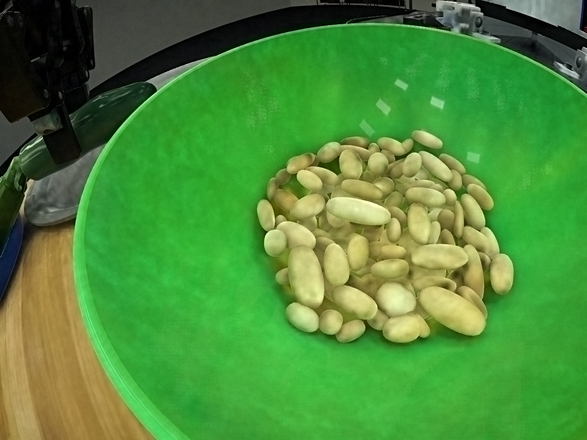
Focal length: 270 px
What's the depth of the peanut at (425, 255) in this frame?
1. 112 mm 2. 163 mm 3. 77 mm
3

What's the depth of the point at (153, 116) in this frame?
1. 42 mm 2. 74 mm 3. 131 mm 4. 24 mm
2

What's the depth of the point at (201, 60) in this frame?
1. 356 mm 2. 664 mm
1

